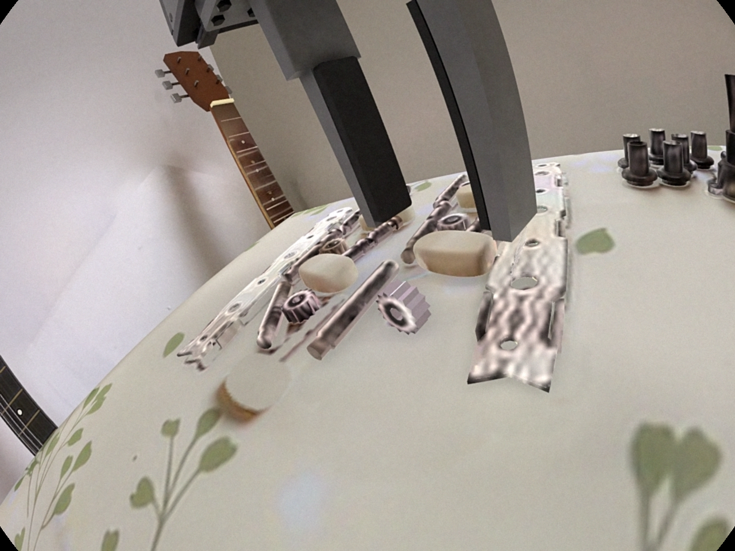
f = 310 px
Straight-line distance, the metal tuner strip at (519, 262) to the acoustic guitar at (198, 82): 56cm.
Between the cream tuner key at (448, 248) and the string post at (335, 335), the distance is 3cm.
The z-distance from the camera to the tuner gear at (414, 307) is 6cm.
From the lens, the cream tuner key at (448, 248) is about 7cm away.
From where the picture was taken, the acoustic guitar at (198, 82) is about 39cm away.
The string post at (335, 335) lies at roughly 6cm from the camera.
